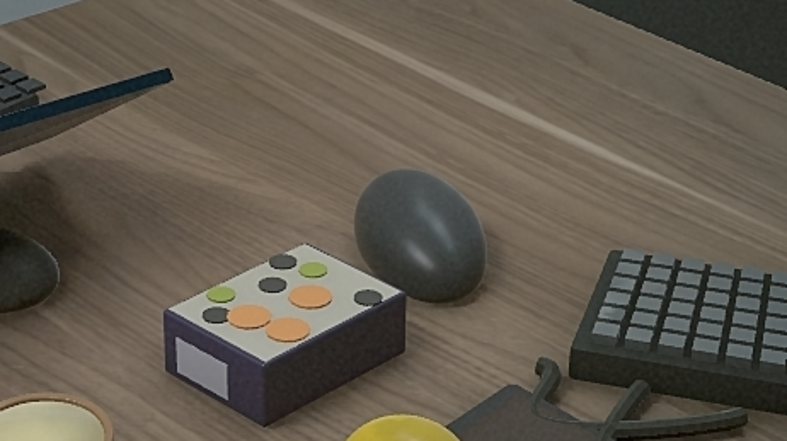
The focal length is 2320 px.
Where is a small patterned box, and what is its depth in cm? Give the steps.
Location: (310, 339)
Opposite edges: (186, 383), (387, 282)
Size in pixels = √((387 - 186)² + (383 - 282)²) = 225 px
Physical size ≈ 11.5 cm
Distance from the camera = focal length · physical size / size in pixels = 2320 · 11.5 / 225 = 118.6 cm
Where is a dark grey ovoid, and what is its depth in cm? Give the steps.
Location: (440, 256)
Opposite edges: (354, 235), (485, 235)
Size in pixels = 485 - 354 = 131 px
Physical size ≈ 7.4 cm
Distance from the camera = focal length · physical size / size in pixels = 2320 · 7.4 / 131 = 131.1 cm
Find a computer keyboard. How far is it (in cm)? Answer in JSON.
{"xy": [726, 329], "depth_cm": 119.3}
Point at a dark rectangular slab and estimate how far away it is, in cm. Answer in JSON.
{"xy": [510, 433], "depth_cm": 112.2}
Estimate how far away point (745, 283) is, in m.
1.222
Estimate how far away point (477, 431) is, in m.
1.123
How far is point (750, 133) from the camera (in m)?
1.429
